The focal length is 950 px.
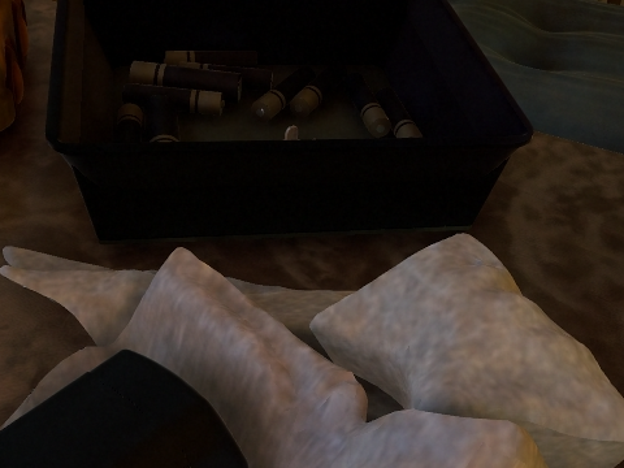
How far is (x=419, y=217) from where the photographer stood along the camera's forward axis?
1.193 ft

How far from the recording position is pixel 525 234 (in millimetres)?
376

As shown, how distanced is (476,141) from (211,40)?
17.8 cm

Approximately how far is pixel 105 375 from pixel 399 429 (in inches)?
3.06

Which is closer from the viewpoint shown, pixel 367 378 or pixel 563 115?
pixel 367 378

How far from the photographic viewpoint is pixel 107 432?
8.39 inches

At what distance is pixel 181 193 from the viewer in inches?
13.20

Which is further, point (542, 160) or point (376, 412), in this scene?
point (542, 160)

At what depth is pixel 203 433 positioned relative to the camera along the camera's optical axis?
21.6 cm

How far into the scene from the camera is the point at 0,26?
39.3 cm

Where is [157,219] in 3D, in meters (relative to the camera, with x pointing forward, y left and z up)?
(0.343, 0.055, 0.005)

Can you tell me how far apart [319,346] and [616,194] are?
0.682ft

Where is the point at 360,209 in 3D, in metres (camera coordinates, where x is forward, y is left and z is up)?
(0.355, -0.018, 0.009)

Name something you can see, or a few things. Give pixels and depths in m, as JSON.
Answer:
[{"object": "battery", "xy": [310, 98], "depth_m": 0.427}, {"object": "black remote control", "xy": [212, 451], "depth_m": 0.216}]

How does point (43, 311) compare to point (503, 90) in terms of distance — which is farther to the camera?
point (503, 90)

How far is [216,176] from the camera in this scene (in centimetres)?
33.0

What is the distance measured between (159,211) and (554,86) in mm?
413

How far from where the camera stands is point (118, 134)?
391 mm
